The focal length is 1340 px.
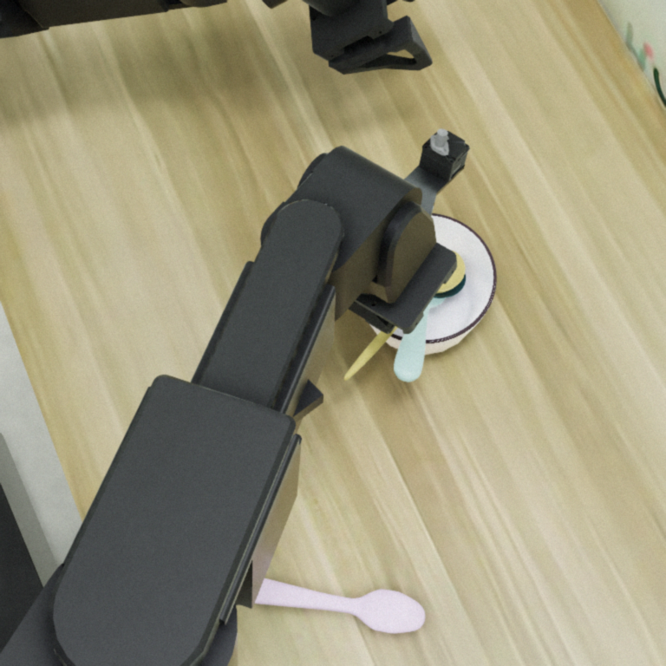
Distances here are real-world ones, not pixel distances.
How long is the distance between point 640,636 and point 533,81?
49.4cm

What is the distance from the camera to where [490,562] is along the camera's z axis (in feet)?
3.392

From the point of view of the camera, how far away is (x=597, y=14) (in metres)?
1.225

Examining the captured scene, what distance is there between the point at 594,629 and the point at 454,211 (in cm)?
36.9

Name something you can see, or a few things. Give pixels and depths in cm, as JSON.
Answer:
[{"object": "yellow spoon", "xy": [378, 341], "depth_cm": 102.7}, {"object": "pink spoon", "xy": [383, 617], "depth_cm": 100.8}]

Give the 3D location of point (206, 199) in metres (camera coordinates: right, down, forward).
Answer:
(-0.110, -0.116, 1.164)

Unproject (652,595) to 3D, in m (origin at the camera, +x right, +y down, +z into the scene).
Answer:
(0.243, 0.200, 1.020)

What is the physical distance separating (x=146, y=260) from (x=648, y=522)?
18.39 inches

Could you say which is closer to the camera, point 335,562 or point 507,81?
point 335,562

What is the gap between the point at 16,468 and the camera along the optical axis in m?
1.812

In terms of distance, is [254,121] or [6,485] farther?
[6,485]

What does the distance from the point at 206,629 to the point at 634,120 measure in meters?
0.713

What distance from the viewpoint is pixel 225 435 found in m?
0.692

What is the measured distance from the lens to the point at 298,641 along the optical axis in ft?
3.332

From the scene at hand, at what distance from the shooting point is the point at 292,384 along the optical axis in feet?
2.448

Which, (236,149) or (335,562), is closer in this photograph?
(335,562)

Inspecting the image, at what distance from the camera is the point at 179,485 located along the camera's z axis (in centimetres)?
67.6

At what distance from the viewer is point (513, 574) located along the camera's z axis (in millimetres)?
1030
